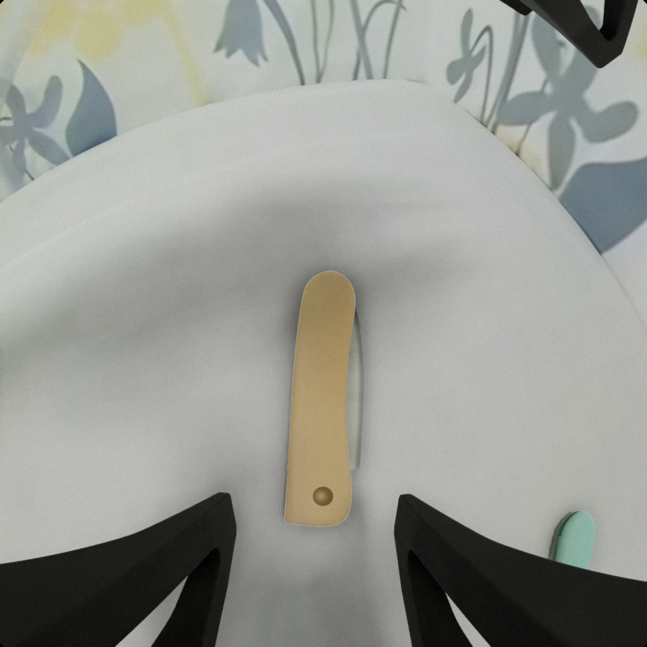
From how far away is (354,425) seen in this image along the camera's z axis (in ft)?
0.352

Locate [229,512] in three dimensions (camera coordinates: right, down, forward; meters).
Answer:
(-0.023, 0.047, 0.065)

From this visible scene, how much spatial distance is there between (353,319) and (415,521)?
0.083m

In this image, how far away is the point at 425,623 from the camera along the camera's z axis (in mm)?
40

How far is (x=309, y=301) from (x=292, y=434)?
0.052 meters

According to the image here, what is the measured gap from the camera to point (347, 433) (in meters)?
0.106

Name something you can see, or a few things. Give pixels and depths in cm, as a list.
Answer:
- tan folding knife (310, 501): 9.2 cm

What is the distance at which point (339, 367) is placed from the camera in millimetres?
113

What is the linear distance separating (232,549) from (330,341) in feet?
0.259

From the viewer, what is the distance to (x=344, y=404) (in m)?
0.108

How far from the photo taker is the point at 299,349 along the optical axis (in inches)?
4.59

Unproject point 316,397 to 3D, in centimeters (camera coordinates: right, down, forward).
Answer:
(-0.2, 2.6, 10.8)

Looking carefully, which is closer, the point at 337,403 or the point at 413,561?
the point at 413,561

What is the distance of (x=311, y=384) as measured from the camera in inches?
4.34

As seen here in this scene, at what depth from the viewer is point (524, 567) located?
26 millimetres

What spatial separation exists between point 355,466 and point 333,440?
12mm

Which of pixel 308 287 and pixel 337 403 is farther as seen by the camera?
pixel 308 287

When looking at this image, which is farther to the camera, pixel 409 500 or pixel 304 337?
pixel 304 337
